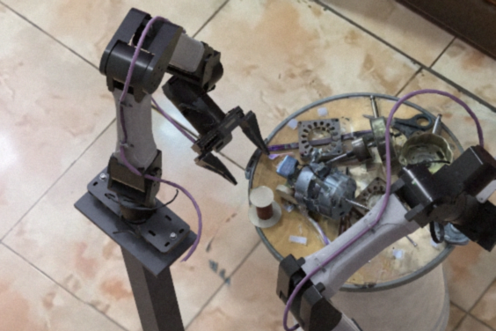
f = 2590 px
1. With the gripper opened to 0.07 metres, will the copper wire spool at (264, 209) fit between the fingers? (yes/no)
Yes
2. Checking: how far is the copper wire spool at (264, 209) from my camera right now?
4.48 metres
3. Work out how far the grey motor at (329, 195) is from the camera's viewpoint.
4.42 metres
